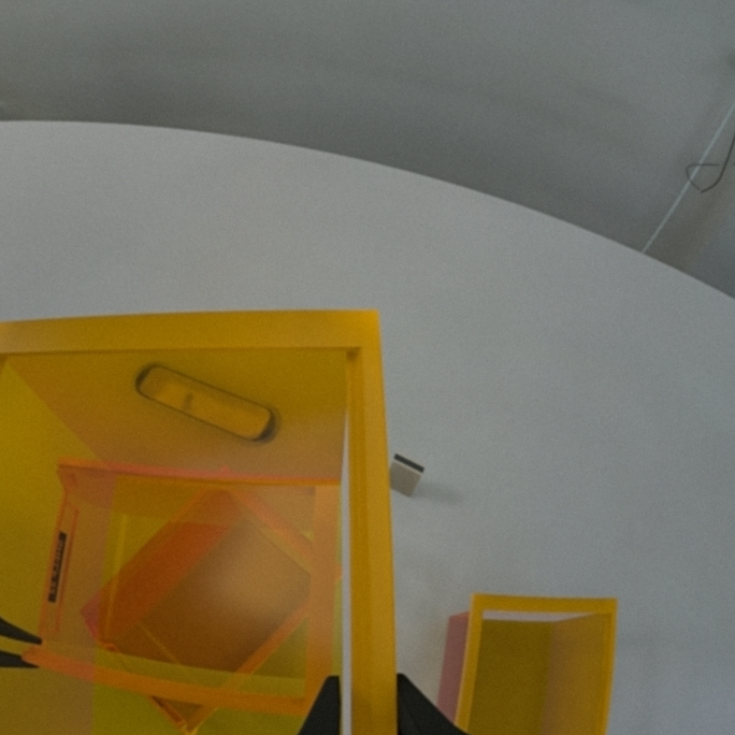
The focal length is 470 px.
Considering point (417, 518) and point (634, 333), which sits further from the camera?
point (634, 333)

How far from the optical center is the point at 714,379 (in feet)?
2.224

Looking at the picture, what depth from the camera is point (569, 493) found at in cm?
55.8

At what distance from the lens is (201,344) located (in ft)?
0.456

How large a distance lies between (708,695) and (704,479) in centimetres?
31.9

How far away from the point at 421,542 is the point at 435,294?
1.226 ft

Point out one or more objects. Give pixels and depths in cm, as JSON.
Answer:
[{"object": "small rectangular block", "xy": [399, 482], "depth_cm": 52.9}]

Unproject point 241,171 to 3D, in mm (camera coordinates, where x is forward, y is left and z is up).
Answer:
(859, 244, 392)

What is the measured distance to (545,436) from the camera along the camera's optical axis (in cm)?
59.9

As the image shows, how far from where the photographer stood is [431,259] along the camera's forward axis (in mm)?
754

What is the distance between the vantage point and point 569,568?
0.505 meters

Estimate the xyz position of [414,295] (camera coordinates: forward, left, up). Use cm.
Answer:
(70.9, -7.2, 10.9)

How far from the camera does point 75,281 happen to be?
2.255ft

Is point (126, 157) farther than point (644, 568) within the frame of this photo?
Yes

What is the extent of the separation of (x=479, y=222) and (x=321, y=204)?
288 mm

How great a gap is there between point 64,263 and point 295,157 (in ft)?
1.633

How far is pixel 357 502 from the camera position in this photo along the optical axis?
12.1 centimetres

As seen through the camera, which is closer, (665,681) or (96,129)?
(665,681)
